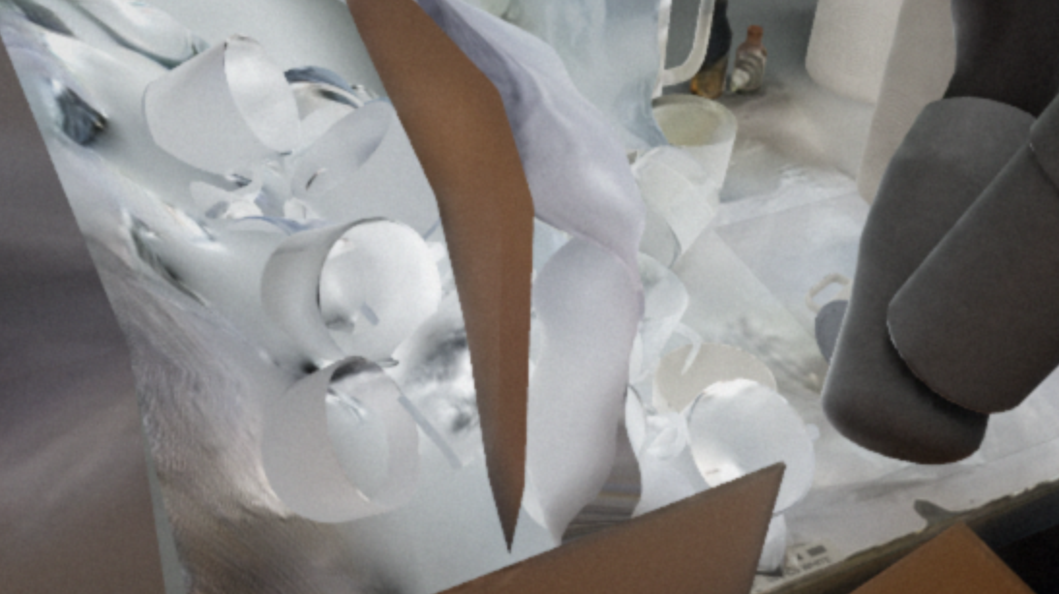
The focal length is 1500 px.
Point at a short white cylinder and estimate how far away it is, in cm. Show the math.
Location: (395, 267)
Edge pixels: (259, 275), (441, 301)
Span in pixels = √((441 − 259)² + (301 − 275)²) = 184 px
Real span ≈ 11.2 cm
Distance from the camera = focal length × real span / span in pixels = 1500 × 11.2 / 184 = 91.3 cm
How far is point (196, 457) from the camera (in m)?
0.816
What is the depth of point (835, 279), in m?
1.261
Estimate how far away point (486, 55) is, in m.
0.843
